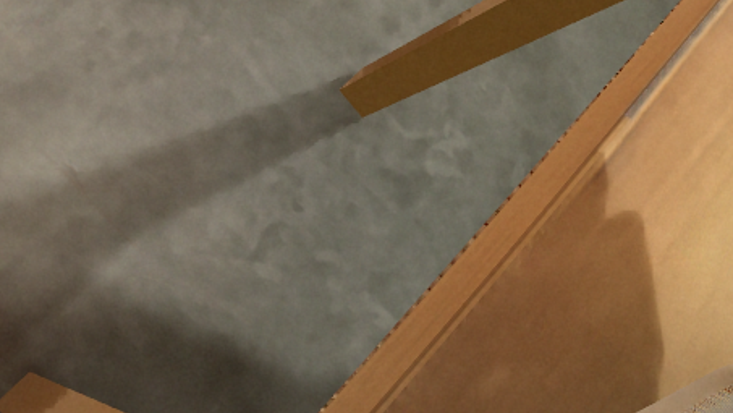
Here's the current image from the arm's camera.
Estimate, in the real 3D scene, the distance from the spot at pixel [28, 381] to the spot at pixel [427, 54]. Use inches.
Answer:
17.0
Estimate the real-world distance between the spot at pixel [534, 25] and the spot at pixel [722, 370]. Use inches.
Answer:
21.7
delta depth the spot at pixel [427, 54] vs the spot at pixel [722, 370]? Use inches.
Answer:
25.5
Compute the depth of the spot at pixel [75, 395] in camera coordinates. Use inches.
Answer:
22.5
What is the distance between the camera and the spot at pixel [534, 25]? Use inches.
Answer:
27.0
Estimate how far from the lens the spot at pixel [28, 381] is. Use inches.
Answer:
30.3
